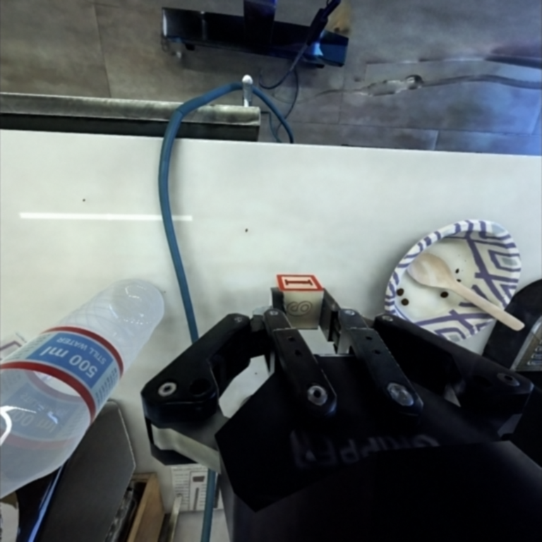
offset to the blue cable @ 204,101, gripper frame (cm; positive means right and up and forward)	-7.7, +16.8, +12.5
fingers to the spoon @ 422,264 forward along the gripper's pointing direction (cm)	8.9
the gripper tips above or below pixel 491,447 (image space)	above
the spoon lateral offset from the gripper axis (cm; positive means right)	+16.8
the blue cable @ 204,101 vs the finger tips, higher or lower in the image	higher
